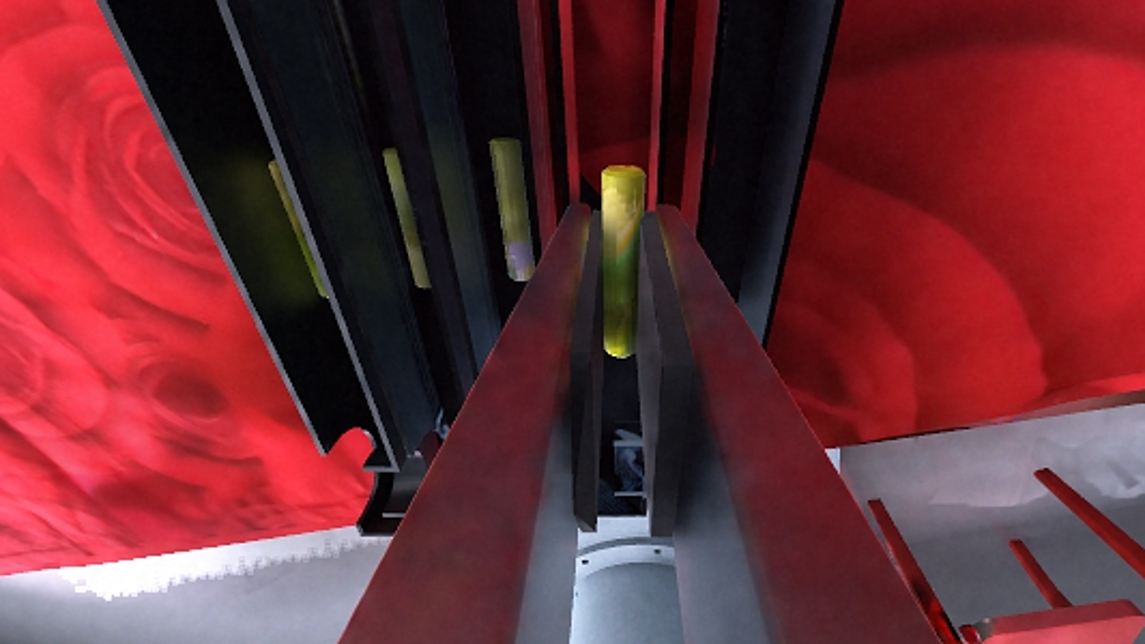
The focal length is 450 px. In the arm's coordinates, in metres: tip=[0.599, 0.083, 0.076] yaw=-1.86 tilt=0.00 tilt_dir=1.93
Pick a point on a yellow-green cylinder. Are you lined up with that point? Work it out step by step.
Yellow-green cylinder: at (516, 205)
Spot straight below the gripper: (621, 218)
Gap right in the picture: about -0.027 m
Gap up in the picture: about 0.004 m
Picture right, in the arm's axes = (cos(yaw), sin(yaw)) = (cos(-1.86), sin(-1.86)) = (-0.285, -0.958)
Picture up, in the arm's axes = (-sin(yaw), cos(yaw)) = (0.958, -0.285)
Move = gap right * picture right + gap up * picture up = -0.027 * (-0.285, -0.958) + 0.004 * (0.958, -0.285) = (0.012, 0.025) m
New position = tip + move = (0.599, 0.083) + (0.012, 0.025) = (0.611, 0.108) m
Distance to move = sqrt(0.012^2 + 0.025^2) = 0.028 m
Lined up (within 0.02 m)? 0.028 >= 0.02, so no
